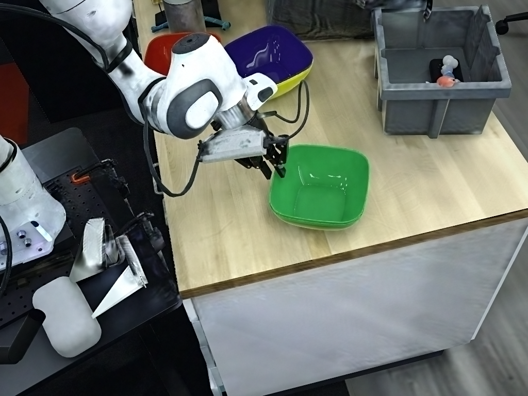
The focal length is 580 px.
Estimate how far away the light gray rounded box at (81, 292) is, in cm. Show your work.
Real size ≈ 23.3 cm
Edge pixels: (46, 333), (128, 240)
Size in the image = sqrt((128 - 46)^2 + (333 - 240)^2) = 124 px
Distance = focal length * real size / size in the image = 580 * 23.3 / 124 = 109.0 cm
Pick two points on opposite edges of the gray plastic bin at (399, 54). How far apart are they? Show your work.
Real size ≈ 27.8 cm
Edge pixels: (374, 75), (505, 65)
Size in the image = sqrt((505 - 374)^2 + (75 - 65)^2) = 131 px
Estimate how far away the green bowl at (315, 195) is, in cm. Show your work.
Real size ≈ 19.8 cm
Edge pixels: (272, 177), (367, 190)
Size in the image = sqrt((367 - 272)^2 + (190 - 177)^2) = 96 px
Distance = focal length * real size / size in the image = 580 * 19.8 / 96 = 119.6 cm
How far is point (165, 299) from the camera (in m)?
1.191
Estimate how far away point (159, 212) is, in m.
2.405
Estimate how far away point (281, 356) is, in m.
1.610
